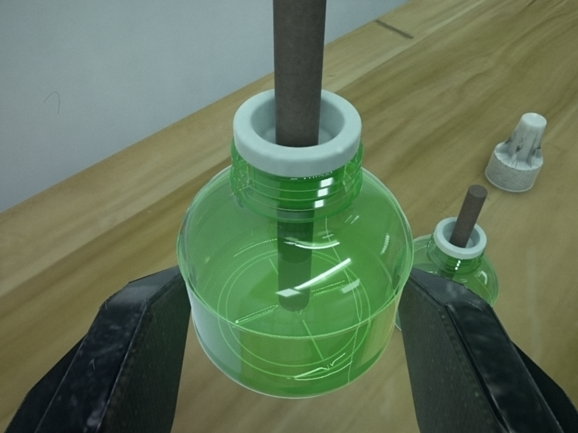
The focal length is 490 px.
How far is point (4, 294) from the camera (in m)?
0.23
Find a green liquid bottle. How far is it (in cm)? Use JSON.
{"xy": [311, 289], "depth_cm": 7.7}
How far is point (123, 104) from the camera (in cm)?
30.7
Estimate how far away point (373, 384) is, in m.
0.20
